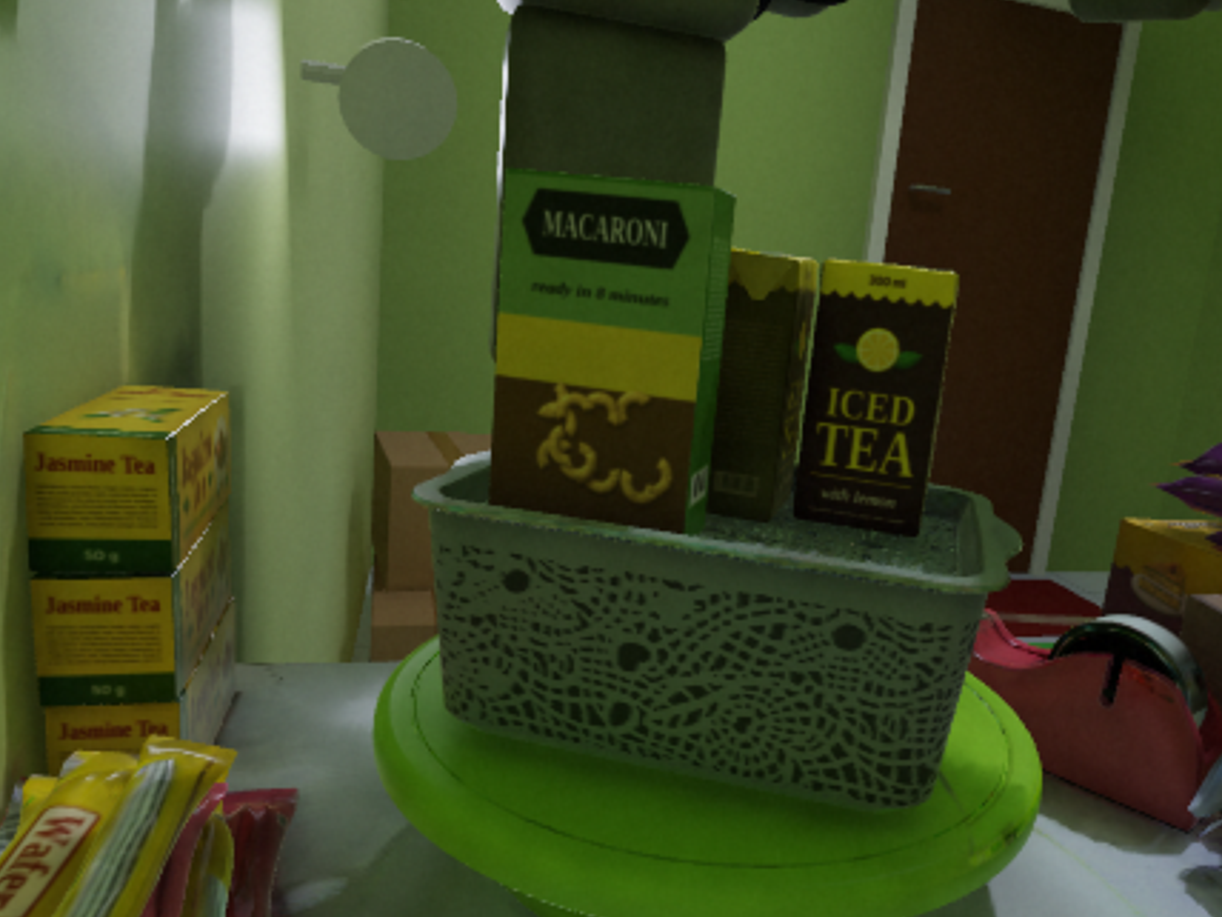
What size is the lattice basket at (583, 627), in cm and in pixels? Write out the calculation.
Physical span ≈ 21.2 cm
Opposite edges: (437, 627), (955, 707)
Apparent span = √((955 − 437)² + (707 − 627)²) = 524 px
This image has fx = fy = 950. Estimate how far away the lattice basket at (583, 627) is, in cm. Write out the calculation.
Depth = focal length × physical span ÷ apparent span = 950 × 21.2 ÷ 524 = 38.4 cm
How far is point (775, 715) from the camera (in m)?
0.37
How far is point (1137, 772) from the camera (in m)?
0.54
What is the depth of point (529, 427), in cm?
40.4
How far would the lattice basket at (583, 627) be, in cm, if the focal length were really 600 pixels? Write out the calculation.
Depth = focal length × physical span ÷ apparent span = 600 × 21.2 ÷ 524 = 24.3 cm
